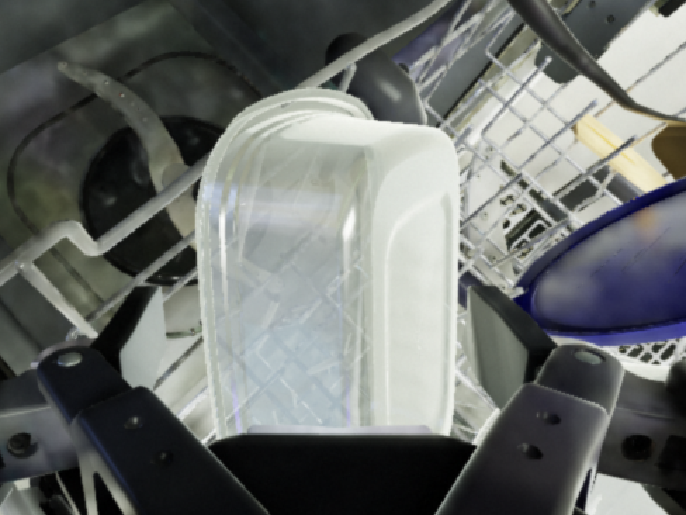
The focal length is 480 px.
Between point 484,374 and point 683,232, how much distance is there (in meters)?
0.23

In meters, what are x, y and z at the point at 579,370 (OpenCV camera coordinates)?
(0.042, 0.021, 0.093)

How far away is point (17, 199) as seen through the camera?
2.110ft

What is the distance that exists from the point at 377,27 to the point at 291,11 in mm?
167

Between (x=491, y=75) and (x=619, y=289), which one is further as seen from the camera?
(x=491, y=75)

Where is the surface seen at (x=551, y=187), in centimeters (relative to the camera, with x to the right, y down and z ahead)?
(29.9, -10.2, 73.7)

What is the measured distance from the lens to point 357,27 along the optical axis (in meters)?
0.66

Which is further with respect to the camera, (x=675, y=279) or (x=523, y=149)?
(x=523, y=149)

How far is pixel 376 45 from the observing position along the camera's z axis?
0.23 m

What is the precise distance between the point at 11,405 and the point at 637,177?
1.606ft

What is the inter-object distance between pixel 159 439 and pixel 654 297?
0.26 metres

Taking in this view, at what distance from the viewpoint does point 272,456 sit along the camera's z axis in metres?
0.07

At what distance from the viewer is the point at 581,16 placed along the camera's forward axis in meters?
0.42

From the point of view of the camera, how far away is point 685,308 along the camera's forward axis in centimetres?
23.0

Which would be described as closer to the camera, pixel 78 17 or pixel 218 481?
pixel 218 481

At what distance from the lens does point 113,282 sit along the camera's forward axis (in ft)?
2.13

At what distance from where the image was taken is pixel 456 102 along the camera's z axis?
0.64 m
